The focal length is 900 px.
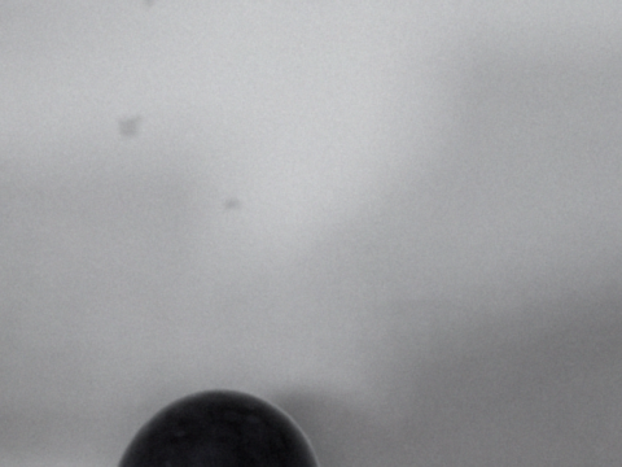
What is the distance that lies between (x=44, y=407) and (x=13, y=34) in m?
0.04

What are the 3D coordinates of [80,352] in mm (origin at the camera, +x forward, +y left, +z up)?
(104, 27, -14)

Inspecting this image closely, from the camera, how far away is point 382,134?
0.10 metres

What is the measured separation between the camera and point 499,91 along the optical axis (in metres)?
0.10

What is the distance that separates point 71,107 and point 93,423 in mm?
37

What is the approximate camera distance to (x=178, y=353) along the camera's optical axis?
104mm

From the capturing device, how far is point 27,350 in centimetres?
10.4

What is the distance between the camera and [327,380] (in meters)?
0.10

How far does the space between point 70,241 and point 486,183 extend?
1.87 inches

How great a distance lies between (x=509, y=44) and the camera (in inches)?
3.88

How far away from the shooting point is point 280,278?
0.336 feet

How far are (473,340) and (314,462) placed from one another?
0.121 ft

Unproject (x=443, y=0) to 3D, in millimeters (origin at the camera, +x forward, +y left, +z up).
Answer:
(98, -14, 25)

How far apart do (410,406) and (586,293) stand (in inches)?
0.94

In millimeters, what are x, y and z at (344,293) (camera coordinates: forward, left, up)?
(103, -4, -7)

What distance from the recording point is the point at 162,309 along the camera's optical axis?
10.3 cm

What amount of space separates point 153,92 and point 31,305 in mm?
28

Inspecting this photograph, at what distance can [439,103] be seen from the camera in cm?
9.9
